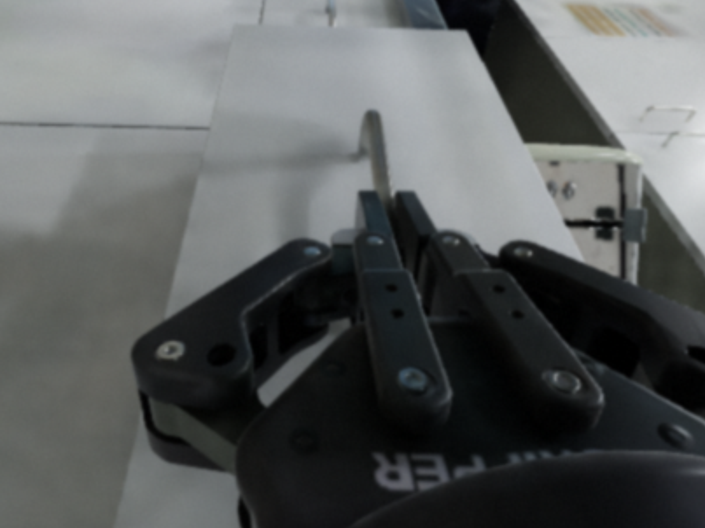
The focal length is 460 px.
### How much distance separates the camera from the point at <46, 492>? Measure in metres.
Roughly 0.210m from the viewpoint.

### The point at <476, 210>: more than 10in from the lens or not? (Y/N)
N.

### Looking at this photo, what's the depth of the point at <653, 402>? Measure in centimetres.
Somewhere near 8.9cm.

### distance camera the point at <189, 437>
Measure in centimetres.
I'd say 8.9cm.

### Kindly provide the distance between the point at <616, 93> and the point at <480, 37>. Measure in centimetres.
They're about 38.6cm apart.

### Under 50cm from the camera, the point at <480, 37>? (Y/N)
N.

